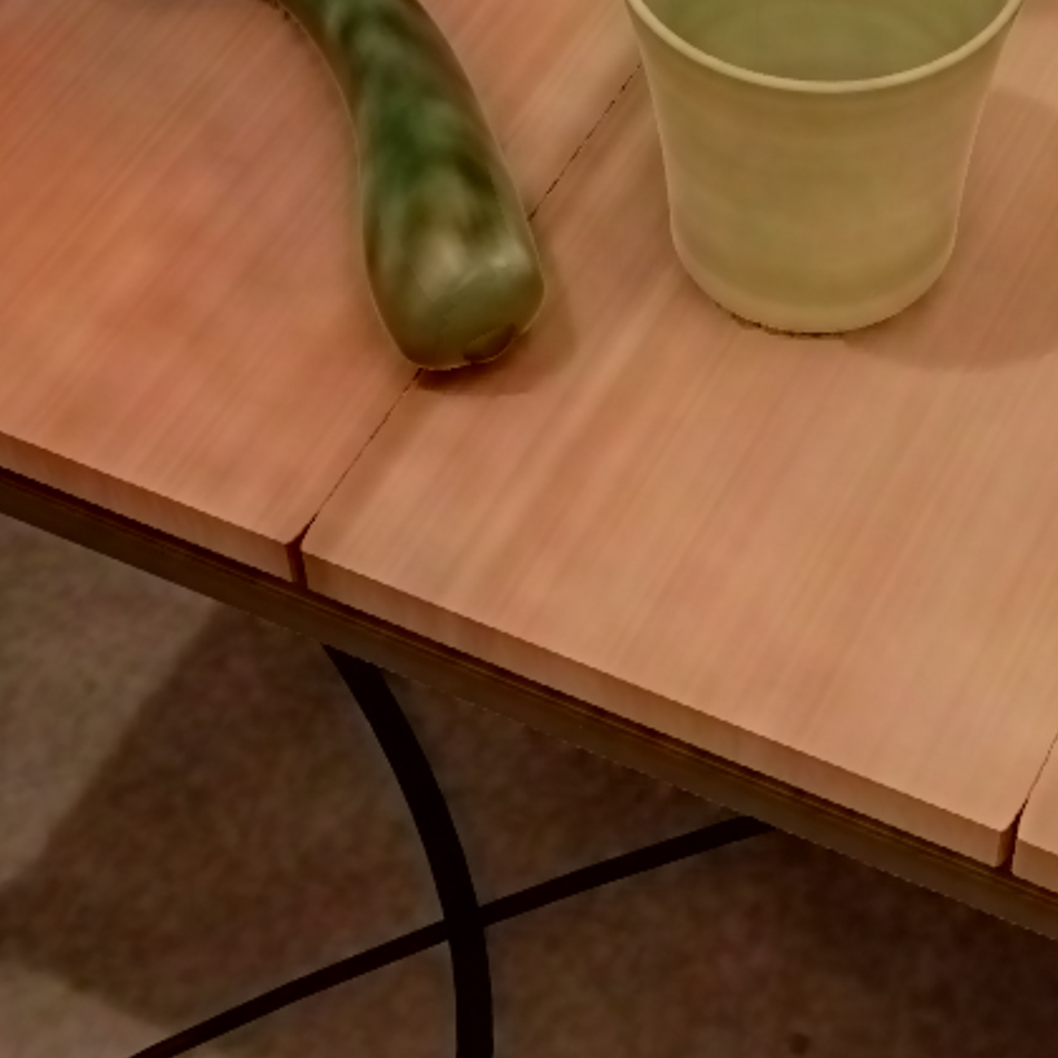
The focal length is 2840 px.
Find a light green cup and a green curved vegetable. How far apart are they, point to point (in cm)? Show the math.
Light green cup: at (794, 200), depth ~ 54.2 cm
Green curved vegetable: at (434, 185), depth ~ 55.6 cm
Offset across the image ~ 7.1 cm
Depth offset = 55.6 - 54.2 = 1.4 cm
Distance = sqrt(offset across the image**2 + depth offset**2) = sqrt(7.1**2 + 1.4**2) = 7.2 cm
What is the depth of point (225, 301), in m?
0.580
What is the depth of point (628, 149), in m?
0.612
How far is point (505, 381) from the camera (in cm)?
57.0
